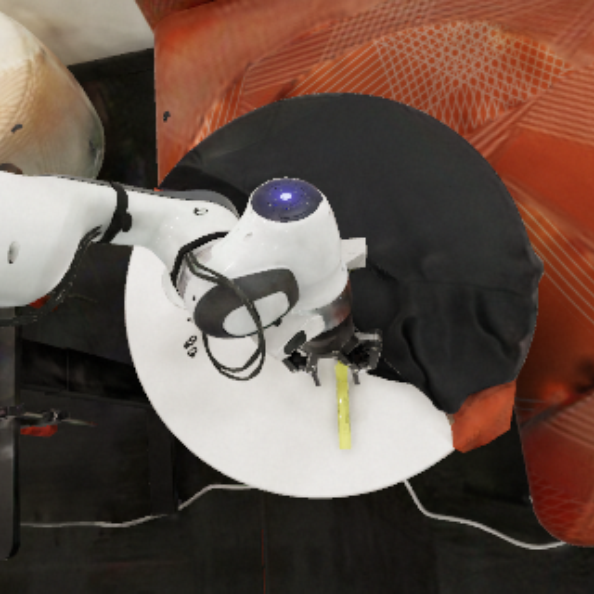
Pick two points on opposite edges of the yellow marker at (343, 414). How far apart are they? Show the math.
Physical span ≈ 8.9 cm
Edges: (342, 382), (345, 448)
Span in the image = sqrt((345 - 342)^2 + (448 - 382)^2) = 66 px
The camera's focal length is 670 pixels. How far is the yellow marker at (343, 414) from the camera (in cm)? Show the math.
Depth = focal length * physical span / span in the image = 670 * 8.9 / 66 = 90.3 cm
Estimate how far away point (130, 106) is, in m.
1.976
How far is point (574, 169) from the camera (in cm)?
119.1
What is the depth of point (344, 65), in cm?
134.9
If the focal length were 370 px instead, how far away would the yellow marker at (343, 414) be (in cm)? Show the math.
Depth = focal length * physical span / span in the image = 370 * 8.9 / 66 = 49.9 cm
